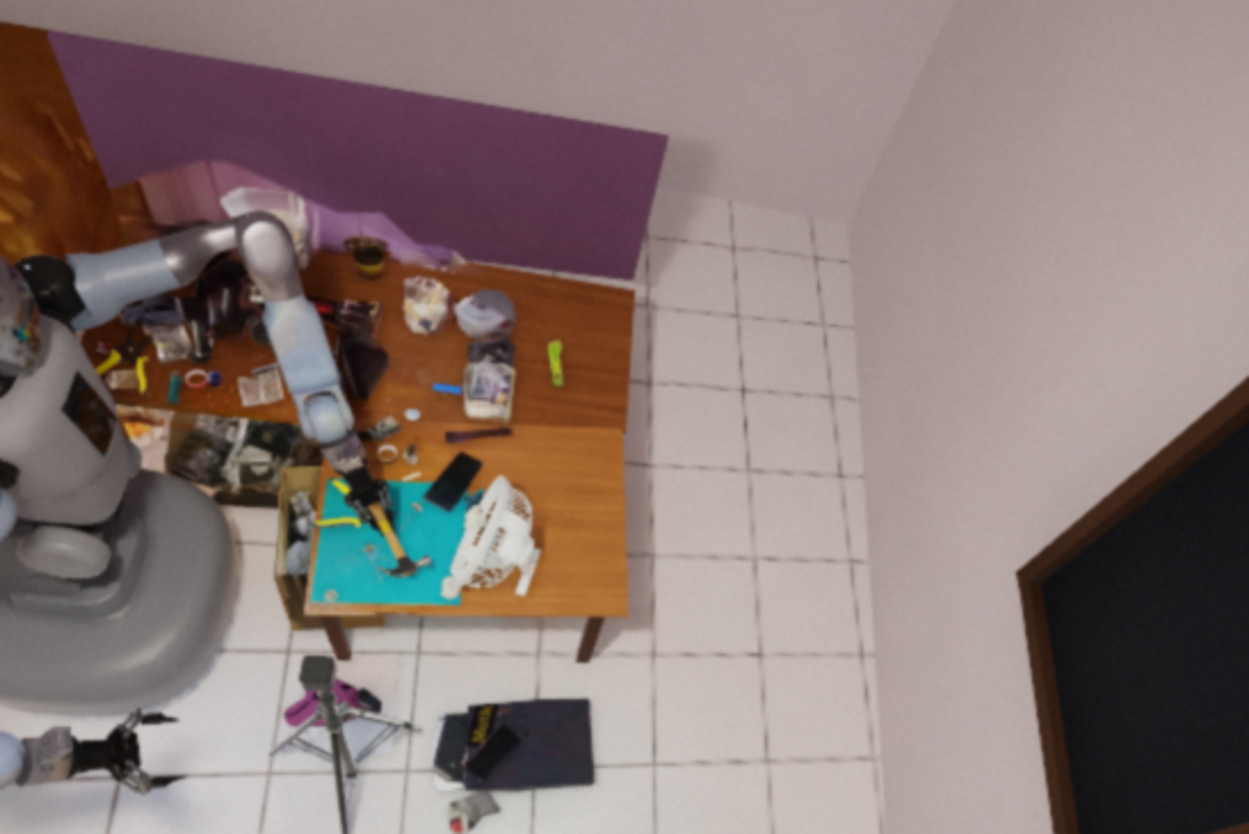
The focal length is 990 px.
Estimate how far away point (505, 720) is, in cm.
247.9
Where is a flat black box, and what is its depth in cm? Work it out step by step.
Pixel: (551, 762)
Opposite edges: (528, 699), (528, 790)
Span in the image = 790 - 699 = 91 px
True span: about 22.5 cm
Distance from the camera = focal length * true span / span in the image = 990 * 22.5 / 91 = 244.8 cm
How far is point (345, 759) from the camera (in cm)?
224.2
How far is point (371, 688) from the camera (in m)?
2.472
